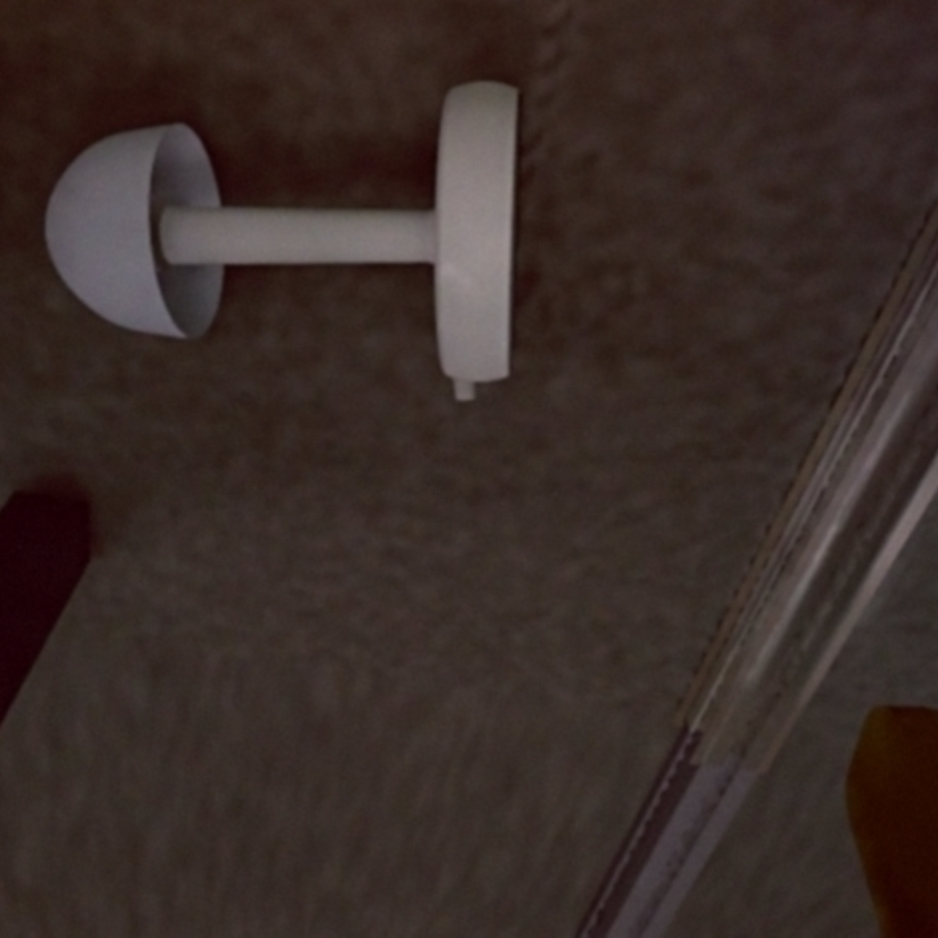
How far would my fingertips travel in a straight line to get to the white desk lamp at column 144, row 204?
Approx. 12 inches
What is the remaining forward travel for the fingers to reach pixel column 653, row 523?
Approx. 14 inches
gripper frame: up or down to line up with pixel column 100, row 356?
Down
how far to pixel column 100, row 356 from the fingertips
Approx. 16 inches
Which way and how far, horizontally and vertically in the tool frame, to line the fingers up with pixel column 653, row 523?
Right by 6 inches, down by 9 inches
